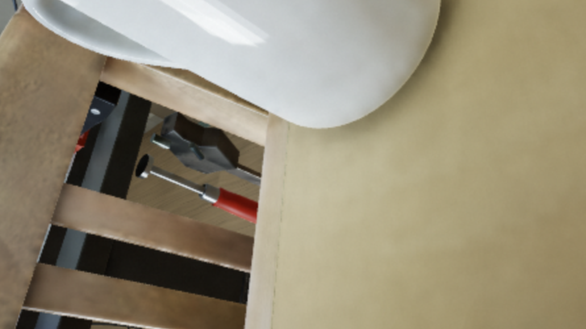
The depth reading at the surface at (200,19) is thirteen centimetres.
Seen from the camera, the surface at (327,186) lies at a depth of eighteen centimetres.
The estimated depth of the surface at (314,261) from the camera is seventeen centimetres.
